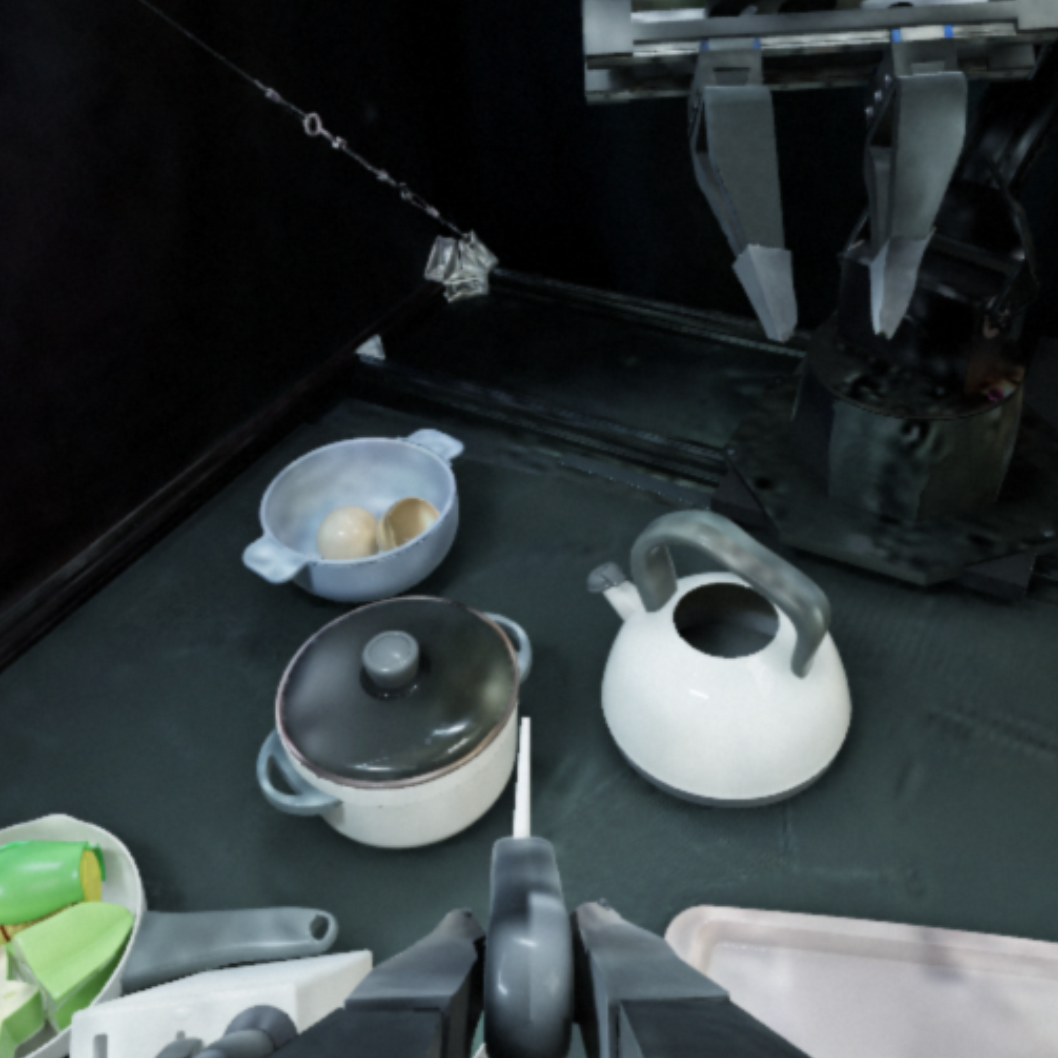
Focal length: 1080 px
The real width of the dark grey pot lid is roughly 4.6 in.
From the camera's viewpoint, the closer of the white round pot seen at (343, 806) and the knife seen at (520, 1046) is the knife.
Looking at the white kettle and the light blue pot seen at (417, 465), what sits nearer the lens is the white kettle.
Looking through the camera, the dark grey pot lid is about 20.0 in away.
